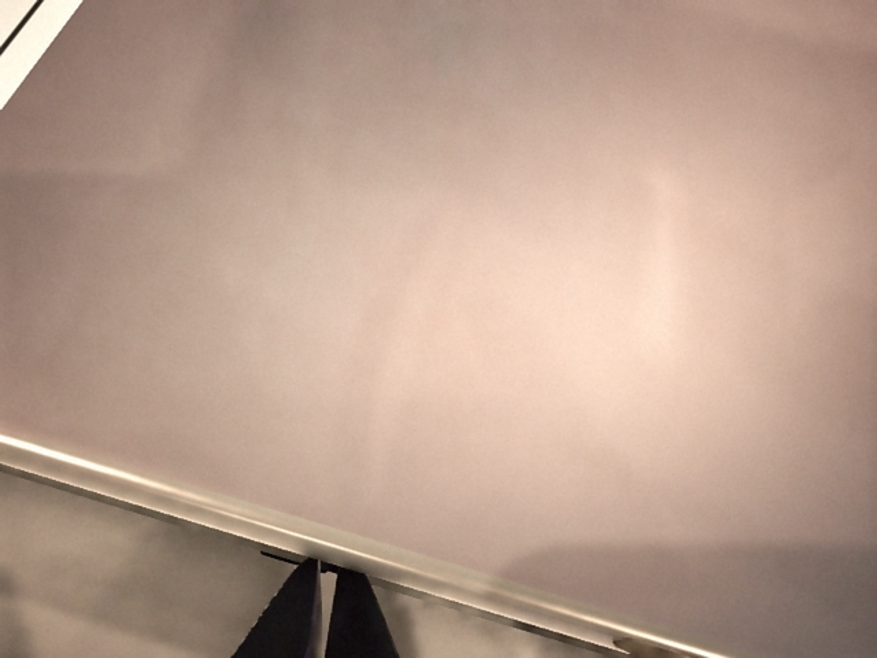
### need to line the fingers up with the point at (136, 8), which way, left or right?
Left.

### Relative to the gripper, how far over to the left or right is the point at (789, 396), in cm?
Right 6.6 cm.

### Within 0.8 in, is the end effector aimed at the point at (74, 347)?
No.

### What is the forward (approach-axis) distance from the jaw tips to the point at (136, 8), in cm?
About 6.7 cm.

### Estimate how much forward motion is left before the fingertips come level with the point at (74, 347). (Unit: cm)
About 1.6 cm.

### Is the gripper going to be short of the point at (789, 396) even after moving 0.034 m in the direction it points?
No.

